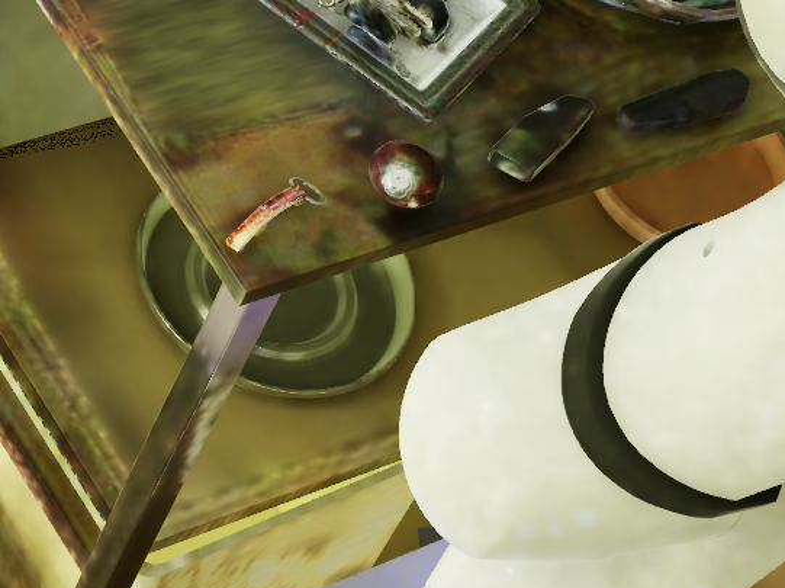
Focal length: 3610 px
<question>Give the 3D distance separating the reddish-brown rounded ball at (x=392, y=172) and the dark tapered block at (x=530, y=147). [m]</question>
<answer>Around 0.11 m, point to point.</answer>
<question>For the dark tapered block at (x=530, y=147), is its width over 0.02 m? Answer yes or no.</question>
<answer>yes</answer>
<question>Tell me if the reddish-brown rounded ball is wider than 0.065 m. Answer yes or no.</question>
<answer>no</answer>
